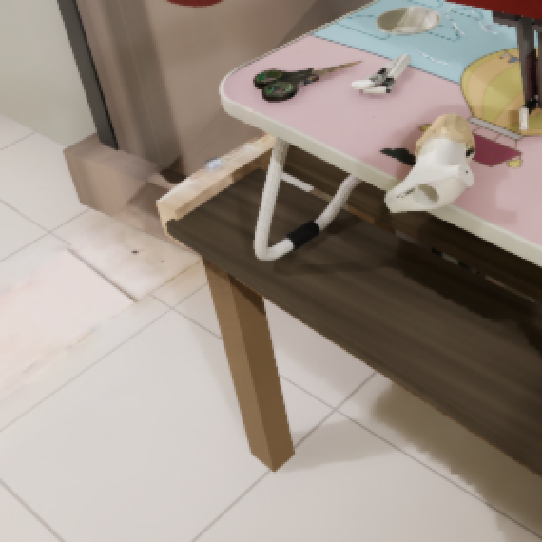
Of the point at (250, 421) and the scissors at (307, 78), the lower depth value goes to the scissors at (307, 78).
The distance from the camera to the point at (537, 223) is 693 mm.
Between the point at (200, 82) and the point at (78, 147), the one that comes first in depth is the point at (200, 82).
